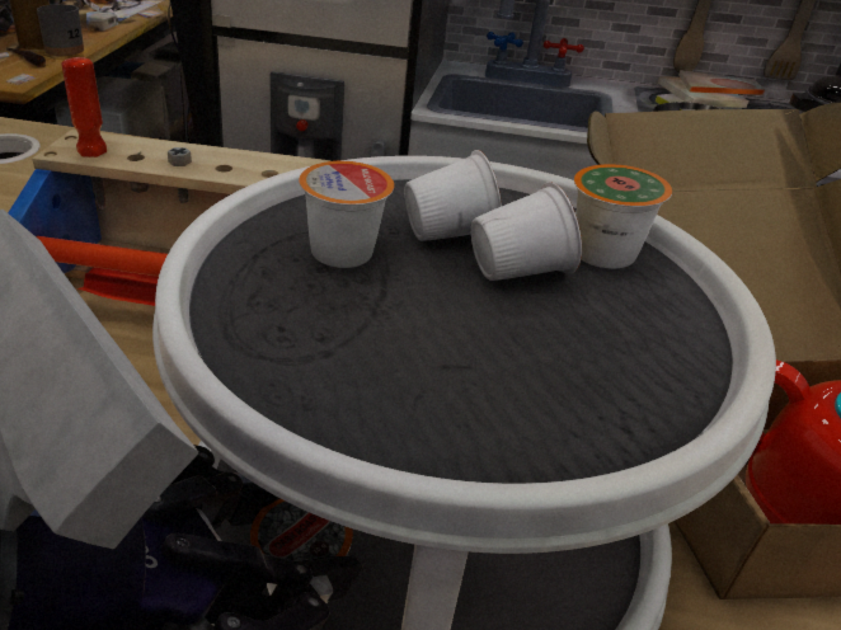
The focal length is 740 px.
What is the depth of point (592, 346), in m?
0.36
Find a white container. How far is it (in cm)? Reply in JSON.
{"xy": [332, 220], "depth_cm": 38.6}
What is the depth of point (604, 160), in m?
0.56
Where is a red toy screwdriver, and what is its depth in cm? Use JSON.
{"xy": [88, 100], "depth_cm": 61.4}
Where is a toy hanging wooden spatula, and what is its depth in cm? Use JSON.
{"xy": [778, 66], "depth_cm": 110.9}
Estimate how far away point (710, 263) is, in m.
0.40
